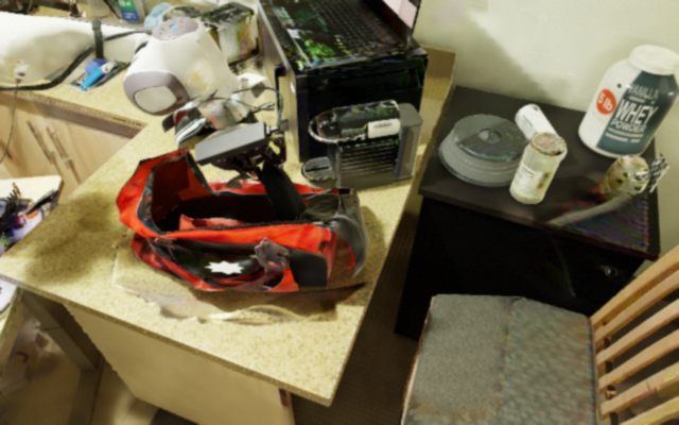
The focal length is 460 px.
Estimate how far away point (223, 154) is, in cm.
78.4
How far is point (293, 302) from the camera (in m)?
1.014
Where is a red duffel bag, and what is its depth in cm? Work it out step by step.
Position in the image: (260, 259)
Edges: (116, 198), (365, 261)
Apparent size = sqrt((365 - 116)**2 + (261 - 198)**2) = 257 px
True size ~ 52.9 cm
Depth = focal length * true size / apparent size = 460 * 52.9 / 257 = 94.7 cm
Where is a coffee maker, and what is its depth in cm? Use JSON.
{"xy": [358, 162], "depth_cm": 117.4}
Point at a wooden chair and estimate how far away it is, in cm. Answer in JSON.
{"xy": [481, 357], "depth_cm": 113.9}
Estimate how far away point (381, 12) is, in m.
1.251
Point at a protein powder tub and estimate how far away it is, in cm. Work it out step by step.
Position in the image: (627, 104)
Edges: (606, 156), (648, 72)
Apparent size = sqrt((648 - 606)**2 + (156 - 72)**2) = 94 px
True size ~ 25.8 cm
Depth = focal length * true size / apparent size = 460 * 25.8 / 94 = 126.3 cm
